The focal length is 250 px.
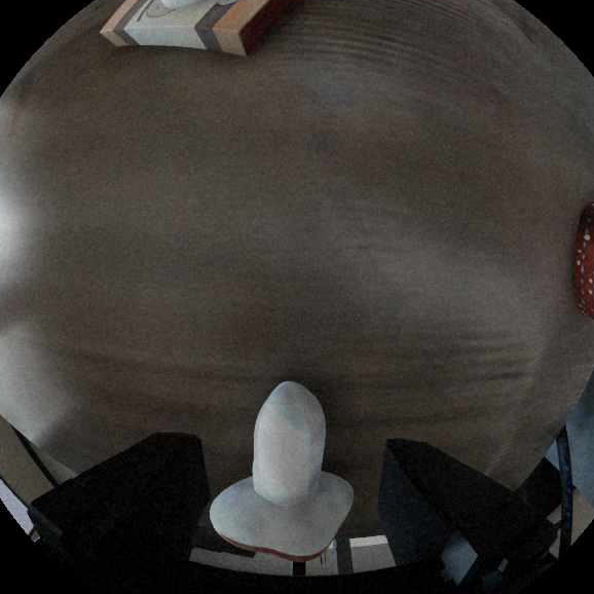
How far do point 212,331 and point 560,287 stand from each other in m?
0.158

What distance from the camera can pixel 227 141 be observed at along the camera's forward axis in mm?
66

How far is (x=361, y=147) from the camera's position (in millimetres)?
65

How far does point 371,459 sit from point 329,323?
76 millimetres

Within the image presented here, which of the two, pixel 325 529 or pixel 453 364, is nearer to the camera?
pixel 325 529

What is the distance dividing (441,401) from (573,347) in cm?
10.5

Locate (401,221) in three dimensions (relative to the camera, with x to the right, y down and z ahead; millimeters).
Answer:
(32, -24, 71)

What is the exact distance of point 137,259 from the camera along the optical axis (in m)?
0.077

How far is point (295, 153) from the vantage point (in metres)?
0.067

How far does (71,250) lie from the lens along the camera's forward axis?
7.7 cm

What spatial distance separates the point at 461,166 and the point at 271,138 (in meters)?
0.064

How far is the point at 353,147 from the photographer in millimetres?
66

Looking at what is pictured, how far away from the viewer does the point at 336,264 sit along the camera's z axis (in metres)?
0.076

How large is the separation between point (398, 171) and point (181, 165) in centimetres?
6.9

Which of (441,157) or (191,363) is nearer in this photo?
(441,157)

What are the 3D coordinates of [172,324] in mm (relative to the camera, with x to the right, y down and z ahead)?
(-45, 10, 83)

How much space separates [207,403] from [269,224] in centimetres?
7.4

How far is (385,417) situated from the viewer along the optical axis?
91 millimetres

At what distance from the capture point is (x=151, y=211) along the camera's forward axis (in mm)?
72

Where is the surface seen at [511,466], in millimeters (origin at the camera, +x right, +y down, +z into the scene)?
(162, 129, 109)
